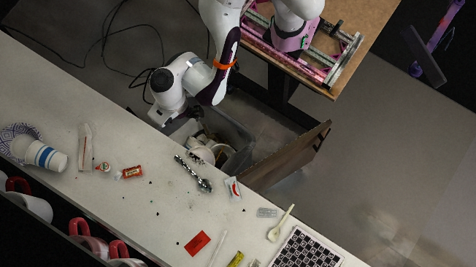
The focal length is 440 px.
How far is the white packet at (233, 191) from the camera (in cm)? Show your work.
Physical size ≈ 8.8 cm
Endpoints: (229, 177), (236, 201)
Size in pixels = √((236 - 229)² + (201 - 177)²) = 25 px
Distance from the camera = focal length × physical size / size in pixels = 440 × 8.8 / 25 = 154.9 cm
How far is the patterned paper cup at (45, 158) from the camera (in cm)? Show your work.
Physical size ≈ 7.0 cm
Endpoints: (42, 166), (51, 148)
Size in pixels = √((51 - 42)² + (166 - 148)²) = 20 px
Distance from the camera = focal length × physical size / size in pixels = 440 × 7.0 / 20 = 154.0 cm
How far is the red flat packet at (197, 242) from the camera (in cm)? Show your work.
Physical size ≈ 8.6 cm
Endpoints: (188, 252), (206, 234)
Size in pixels = √((206 - 188)² + (252 - 234)²) = 25 px
Distance from the camera = focal length × physical size / size in pixels = 440 × 8.6 / 25 = 151.4 cm
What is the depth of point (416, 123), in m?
2.543
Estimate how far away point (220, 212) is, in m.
1.543
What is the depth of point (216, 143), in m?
2.139
